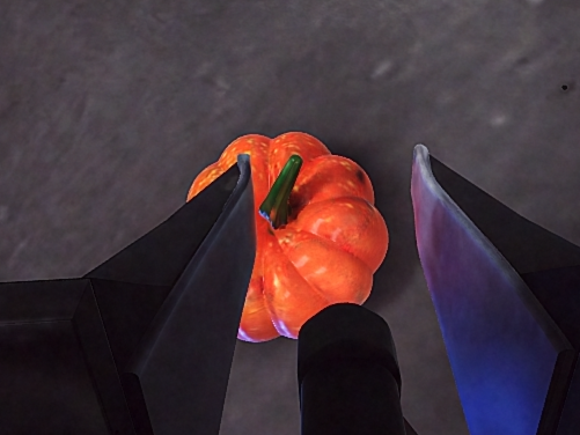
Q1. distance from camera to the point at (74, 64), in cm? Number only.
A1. 31.8

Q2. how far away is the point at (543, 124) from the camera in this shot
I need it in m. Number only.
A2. 0.264

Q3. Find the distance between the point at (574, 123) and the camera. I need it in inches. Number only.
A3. 10.3

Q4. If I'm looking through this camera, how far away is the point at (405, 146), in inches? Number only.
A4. 10.7

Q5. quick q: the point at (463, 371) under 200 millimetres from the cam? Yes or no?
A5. Yes

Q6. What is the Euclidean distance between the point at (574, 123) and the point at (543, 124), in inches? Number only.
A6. 0.5

